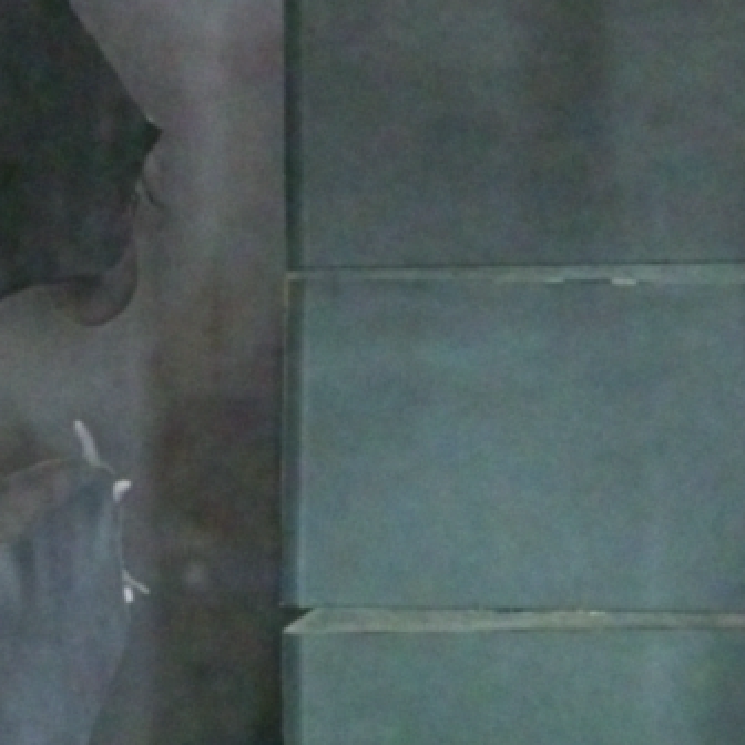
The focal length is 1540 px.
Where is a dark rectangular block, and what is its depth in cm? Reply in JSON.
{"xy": [593, 495], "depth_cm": 9.8}
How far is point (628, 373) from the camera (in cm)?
9.8
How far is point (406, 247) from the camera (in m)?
0.10
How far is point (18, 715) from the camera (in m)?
0.09
